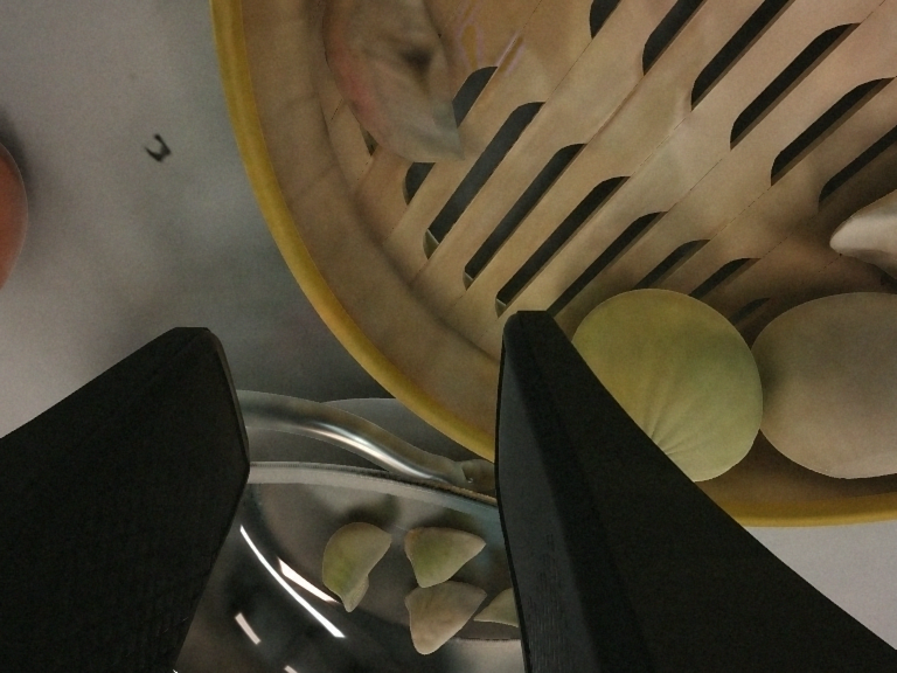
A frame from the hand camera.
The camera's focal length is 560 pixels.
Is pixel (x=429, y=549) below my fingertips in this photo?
Yes.
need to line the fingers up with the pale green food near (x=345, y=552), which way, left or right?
Left.
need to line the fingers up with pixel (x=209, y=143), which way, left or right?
Left.
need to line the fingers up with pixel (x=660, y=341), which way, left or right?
Right.
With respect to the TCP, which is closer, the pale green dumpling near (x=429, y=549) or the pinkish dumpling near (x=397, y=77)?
The pinkish dumpling.
